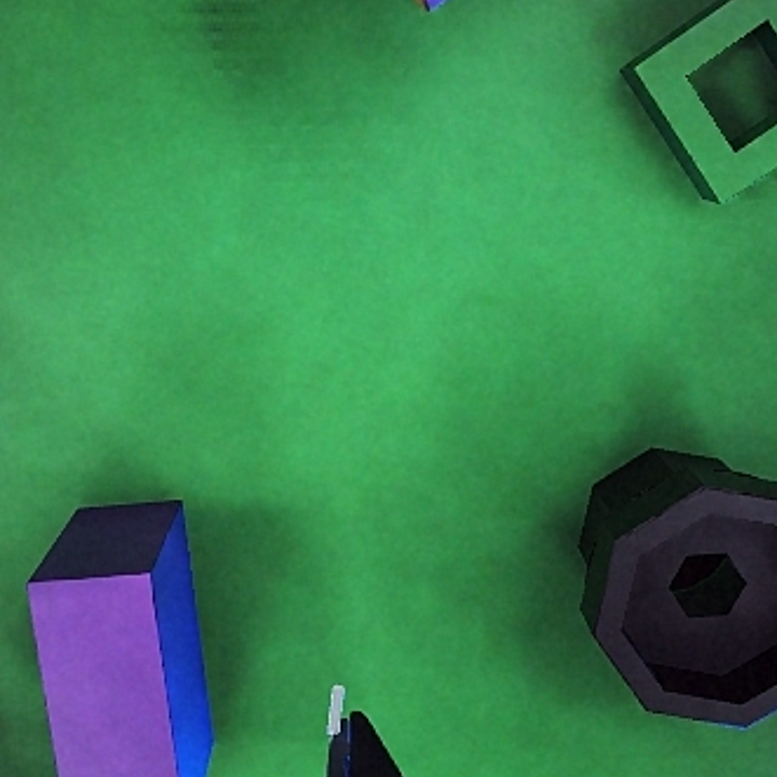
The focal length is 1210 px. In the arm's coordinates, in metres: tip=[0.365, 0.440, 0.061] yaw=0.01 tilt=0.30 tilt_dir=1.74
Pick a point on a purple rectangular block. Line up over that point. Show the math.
Purple rectangular block: at (127, 642)
Where the gripper would land: (213, 527)
Gap right in the picture: about -0.007 m
Gap up in the picture: about -0.005 m
Picture right, in the arm's axes = (cos(yaw), sin(yaw)) = (cos(0.01), sin(0.01)) = (1.000, 0.010)
Picture up, in the arm's axes = (-sin(yaw), cos(yaw)) = (-0.010, 1.000)
Move = gap right * picture right + gap up * picture up = -0.007 * (1.000, 0.010) + (-0.005) * (-0.010, 1.000) = (-0.007, -0.005) m
Target = tip + move = (0.365, 0.440) + (-0.007, -0.005) = (0.358, 0.435) m
Length of the move = sqrt((-0.007)^2 + (-0.005)^2) = 0.009 m
Lined up before moving (within 0.02 m)? 0.009 < 0.02, so yes
